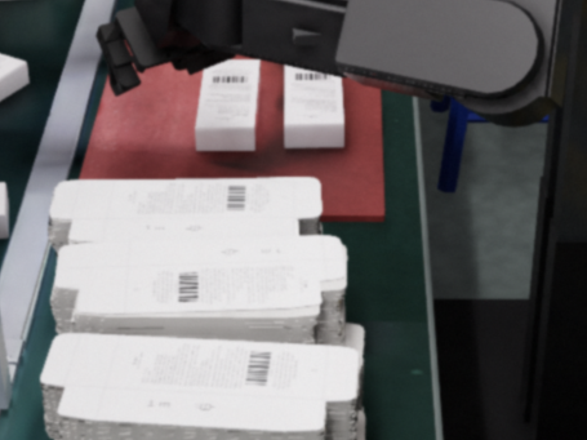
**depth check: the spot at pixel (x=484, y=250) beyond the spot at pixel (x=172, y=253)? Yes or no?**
yes

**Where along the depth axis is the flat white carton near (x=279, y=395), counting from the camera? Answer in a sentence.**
It's roughly 1.09 m from the lens.

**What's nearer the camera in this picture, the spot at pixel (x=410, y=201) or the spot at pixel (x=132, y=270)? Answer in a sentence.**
That's the spot at pixel (x=132, y=270).

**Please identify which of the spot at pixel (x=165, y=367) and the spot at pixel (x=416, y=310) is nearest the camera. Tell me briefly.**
The spot at pixel (x=165, y=367), I think.

